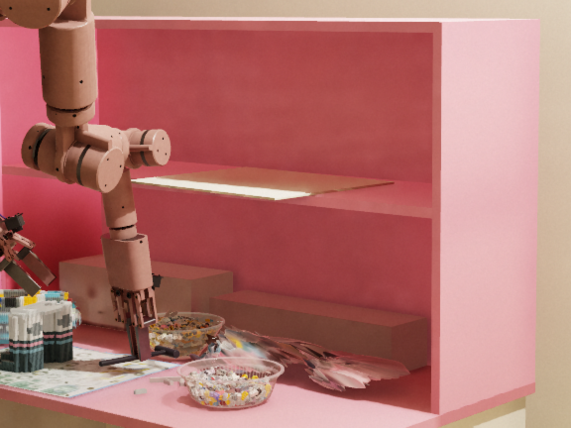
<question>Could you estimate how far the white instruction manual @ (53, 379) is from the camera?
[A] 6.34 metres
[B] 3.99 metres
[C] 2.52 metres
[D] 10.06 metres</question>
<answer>[C] 2.52 metres</answer>
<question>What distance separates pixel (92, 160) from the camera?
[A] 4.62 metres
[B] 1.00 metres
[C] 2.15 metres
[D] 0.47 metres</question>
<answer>[C] 2.15 metres</answer>
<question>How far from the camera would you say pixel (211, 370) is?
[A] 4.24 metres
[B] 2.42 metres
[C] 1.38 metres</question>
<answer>[B] 2.42 metres</answer>
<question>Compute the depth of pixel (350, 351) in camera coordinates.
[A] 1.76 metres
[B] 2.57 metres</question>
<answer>[B] 2.57 metres</answer>
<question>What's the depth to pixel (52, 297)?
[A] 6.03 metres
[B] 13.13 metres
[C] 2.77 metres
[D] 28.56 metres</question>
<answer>[C] 2.77 metres</answer>
